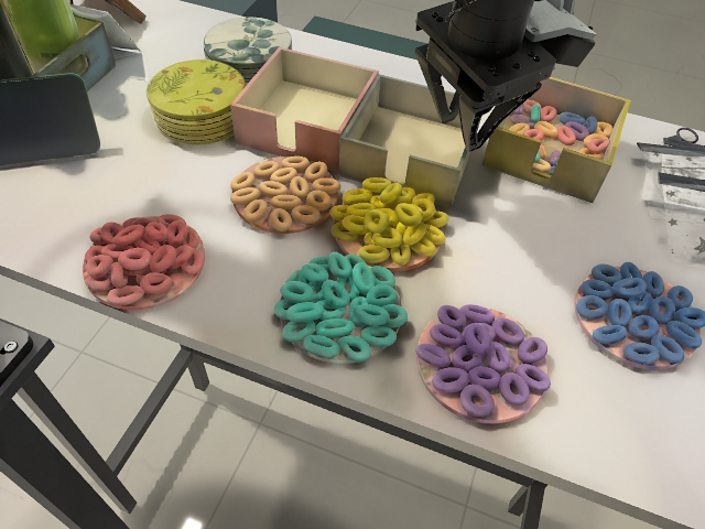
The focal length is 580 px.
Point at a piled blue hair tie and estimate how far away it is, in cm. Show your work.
Pixel: (614, 335)
Edges: (592, 334), (626, 334)
Size in pixels = 626 - 592 = 34 px
True size: about 2.7 cm
Depth = focal length * true size / size in pixels = 580 * 2.7 / 34 = 46.1 cm
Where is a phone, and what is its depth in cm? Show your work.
Pixel: (36, 129)
Edges: (40, 76), (51, 159)
Size in pixels = sqrt((51 - 40)^2 + (159 - 76)^2) = 84 px
True size: about 7.9 cm
Depth = focal length * true size / size in pixels = 580 * 7.9 / 84 = 54.5 cm
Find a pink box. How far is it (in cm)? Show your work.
Pixel: (320, 112)
Edges: (242, 89), (351, 119)
Size in pixels = sqrt((351 - 242)^2 + (119 - 89)^2) = 113 px
True size: about 11.8 cm
Depth = focal length * true size / size in pixels = 580 * 11.8 / 113 = 60.6 cm
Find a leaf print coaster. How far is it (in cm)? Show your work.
Pixel: (250, 39)
Edges: (202, 42), (291, 42)
Size in pixels = 291 - 202 = 89 px
True size: about 10.1 cm
Depth = focal length * true size / size in pixels = 580 * 10.1 / 89 = 65.8 cm
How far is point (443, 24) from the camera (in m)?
0.461
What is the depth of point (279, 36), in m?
0.676
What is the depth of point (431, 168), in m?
0.538
